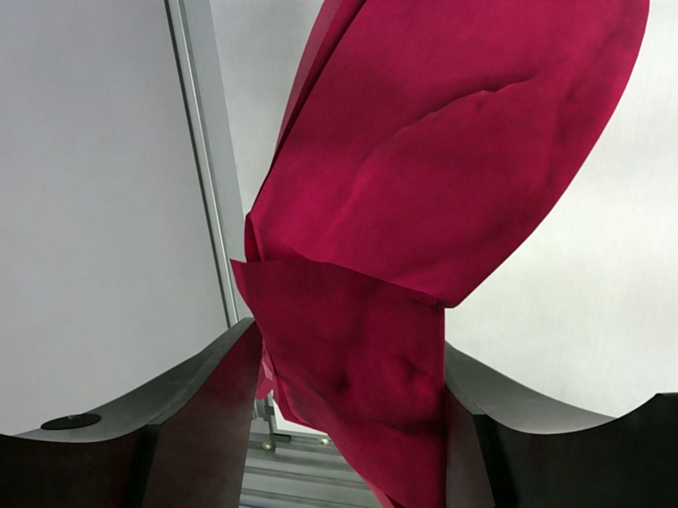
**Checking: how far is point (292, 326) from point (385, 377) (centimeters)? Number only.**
2.4

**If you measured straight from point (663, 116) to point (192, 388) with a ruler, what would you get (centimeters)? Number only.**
25.9

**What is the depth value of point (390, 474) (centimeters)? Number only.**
11.3

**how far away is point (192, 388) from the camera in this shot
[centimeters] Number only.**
9.4

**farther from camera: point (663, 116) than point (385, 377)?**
Yep.

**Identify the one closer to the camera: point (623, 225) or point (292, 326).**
point (292, 326)

